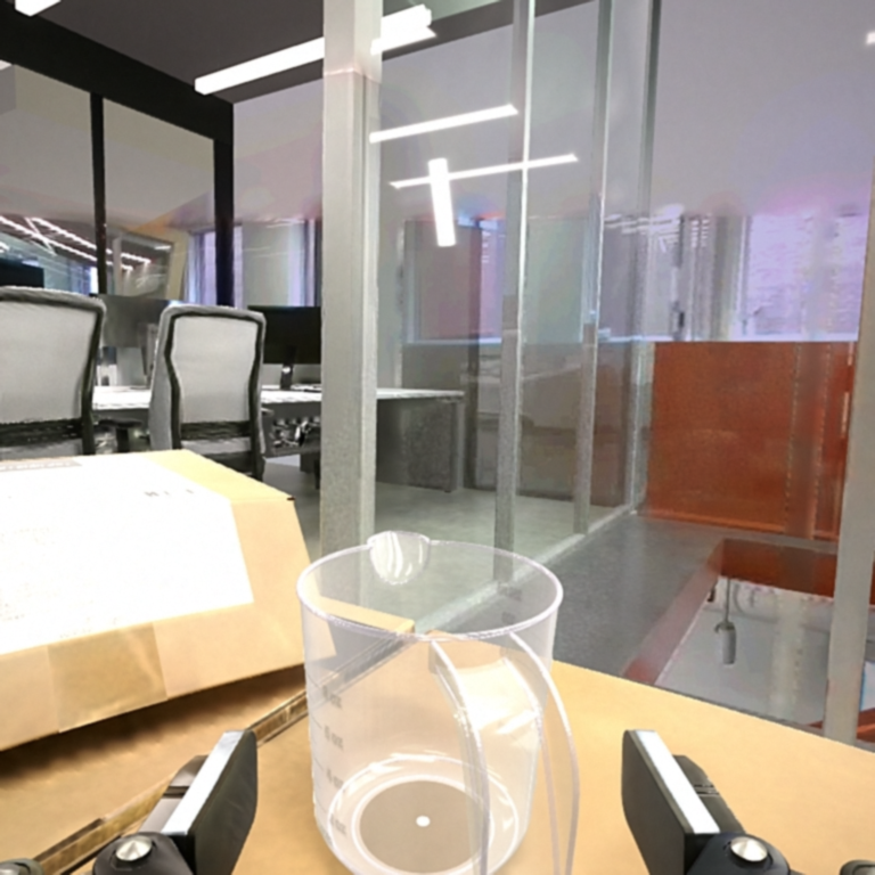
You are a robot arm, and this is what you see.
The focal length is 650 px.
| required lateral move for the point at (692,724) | Right. |
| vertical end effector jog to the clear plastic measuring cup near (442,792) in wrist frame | Down 1.9cm. |
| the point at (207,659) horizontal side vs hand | Left. |
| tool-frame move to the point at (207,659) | Left 9.5cm, down 2.4cm, forward 10.2cm. |
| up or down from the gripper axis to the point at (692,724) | Down. |
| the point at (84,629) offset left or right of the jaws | Left 13.5cm. |
